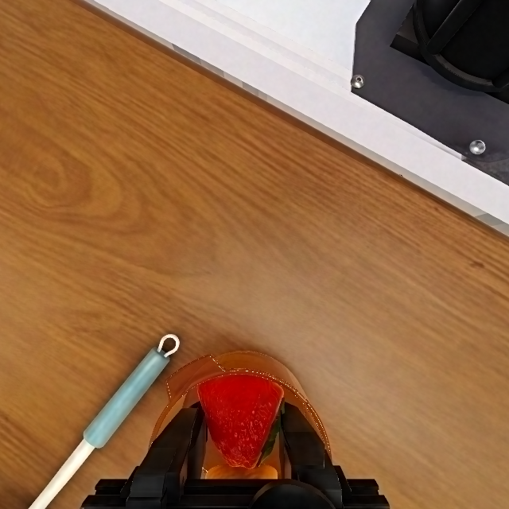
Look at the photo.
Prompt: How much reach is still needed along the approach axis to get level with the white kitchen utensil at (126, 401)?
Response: 0.011 m

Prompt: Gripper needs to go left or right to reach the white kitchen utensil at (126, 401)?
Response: left

